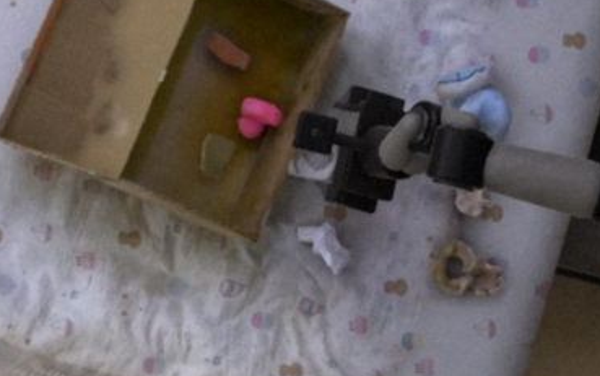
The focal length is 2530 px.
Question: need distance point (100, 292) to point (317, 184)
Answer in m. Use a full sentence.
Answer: The direct distance between point (100, 292) and point (317, 184) works out to 0.28 m.

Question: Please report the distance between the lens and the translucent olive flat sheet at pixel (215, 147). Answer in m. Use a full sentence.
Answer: Judging by eye, the translucent olive flat sheet at pixel (215, 147) is 2.91 m from the camera.

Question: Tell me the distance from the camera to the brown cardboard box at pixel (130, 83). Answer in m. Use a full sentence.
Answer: Judging by eye, the brown cardboard box at pixel (130, 83) is 2.81 m from the camera.

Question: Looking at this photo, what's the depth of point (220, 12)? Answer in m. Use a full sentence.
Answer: Along the camera's viewing axis, point (220, 12) is 2.92 m out.

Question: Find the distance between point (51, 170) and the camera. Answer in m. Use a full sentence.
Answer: Point (51, 170) lies at roughly 2.92 m from the camera.

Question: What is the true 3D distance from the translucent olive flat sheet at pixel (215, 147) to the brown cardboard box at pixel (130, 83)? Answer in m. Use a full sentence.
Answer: The distance separating the translucent olive flat sheet at pixel (215, 147) and the brown cardboard box at pixel (130, 83) is roughly 0.16 m.

